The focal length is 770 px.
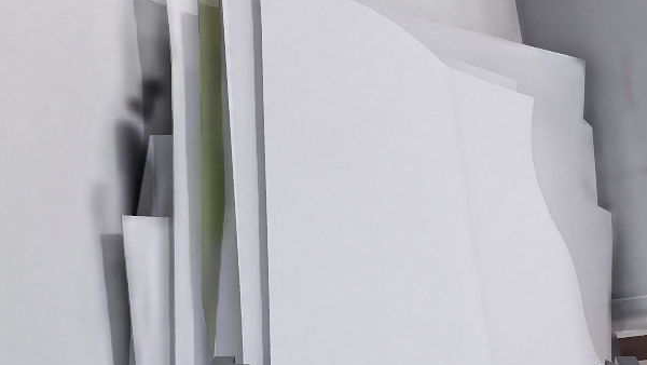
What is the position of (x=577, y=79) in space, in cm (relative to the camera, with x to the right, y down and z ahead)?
(12.6, -5.1, 37.0)

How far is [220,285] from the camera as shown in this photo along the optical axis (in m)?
0.21

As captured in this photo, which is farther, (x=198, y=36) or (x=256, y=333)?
(x=198, y=36)

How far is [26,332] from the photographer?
197 millimetres

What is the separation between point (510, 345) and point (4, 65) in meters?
0.20

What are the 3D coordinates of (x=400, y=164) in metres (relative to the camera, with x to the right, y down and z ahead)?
(0.025, -0.006, 0.249)

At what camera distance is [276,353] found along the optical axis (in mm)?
204

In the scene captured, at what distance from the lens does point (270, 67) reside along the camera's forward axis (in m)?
0.22

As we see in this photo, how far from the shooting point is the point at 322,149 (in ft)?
0.74

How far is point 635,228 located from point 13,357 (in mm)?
278

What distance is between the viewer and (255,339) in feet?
0.68

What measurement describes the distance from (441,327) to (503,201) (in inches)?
3.31

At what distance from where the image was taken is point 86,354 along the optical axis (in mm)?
206

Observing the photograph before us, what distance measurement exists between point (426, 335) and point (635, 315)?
161mm

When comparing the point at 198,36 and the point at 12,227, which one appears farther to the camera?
the point at 198,36

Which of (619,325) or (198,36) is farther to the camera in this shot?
(619,325)

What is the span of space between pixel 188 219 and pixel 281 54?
53 millimetres

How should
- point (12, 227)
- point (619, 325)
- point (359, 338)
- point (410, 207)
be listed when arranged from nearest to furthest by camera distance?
point (12, 227) → point (359, 338) → point (410, 207) → point (619, 325)

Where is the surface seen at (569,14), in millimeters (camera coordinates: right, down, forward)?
(129, -88, 391)

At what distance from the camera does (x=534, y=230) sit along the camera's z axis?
1.074ft

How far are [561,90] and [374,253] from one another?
0.579 feet

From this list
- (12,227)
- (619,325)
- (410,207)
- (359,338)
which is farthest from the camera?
(619,325)

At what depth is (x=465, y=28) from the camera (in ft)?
1.21
